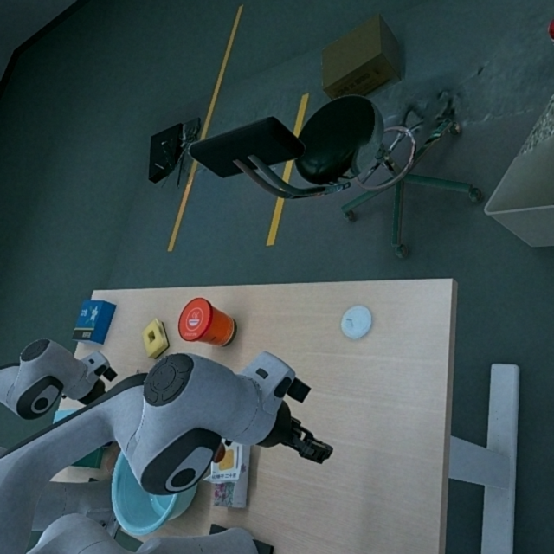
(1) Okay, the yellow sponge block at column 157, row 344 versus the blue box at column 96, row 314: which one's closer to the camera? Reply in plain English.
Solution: The yellow sponge block is nearer the lens.
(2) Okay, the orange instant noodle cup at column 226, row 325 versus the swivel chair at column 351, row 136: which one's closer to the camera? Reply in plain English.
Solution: The orange instant noodle cup is nearer the lens.
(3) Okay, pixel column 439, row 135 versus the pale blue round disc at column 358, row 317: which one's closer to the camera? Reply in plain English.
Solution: The pale blue round disc at column 358, row 317 is nearer the lens.
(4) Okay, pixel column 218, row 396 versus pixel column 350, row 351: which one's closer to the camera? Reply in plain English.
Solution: Pixel column 218, row 396 is nearer the lens.
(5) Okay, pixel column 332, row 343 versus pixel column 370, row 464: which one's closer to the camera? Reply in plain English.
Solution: Pixel column 370, row 464 is nearer the lens.
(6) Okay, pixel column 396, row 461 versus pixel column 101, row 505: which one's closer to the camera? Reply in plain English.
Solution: Pixel column 396, row 461 is nearer the lens.
